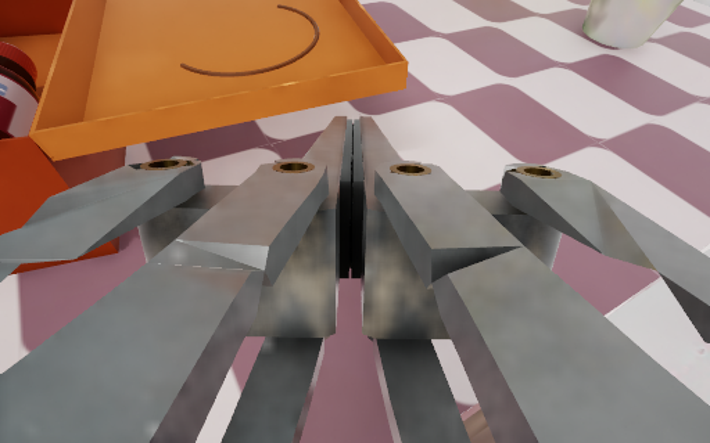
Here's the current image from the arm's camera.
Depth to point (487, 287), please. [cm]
2.5cm
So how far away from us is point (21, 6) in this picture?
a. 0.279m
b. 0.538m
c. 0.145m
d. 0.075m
a
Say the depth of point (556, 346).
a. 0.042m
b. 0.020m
b
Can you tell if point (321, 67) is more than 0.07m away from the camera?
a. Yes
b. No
a
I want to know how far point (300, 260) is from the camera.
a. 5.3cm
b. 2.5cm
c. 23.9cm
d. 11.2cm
a
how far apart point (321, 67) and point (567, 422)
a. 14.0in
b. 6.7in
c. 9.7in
b
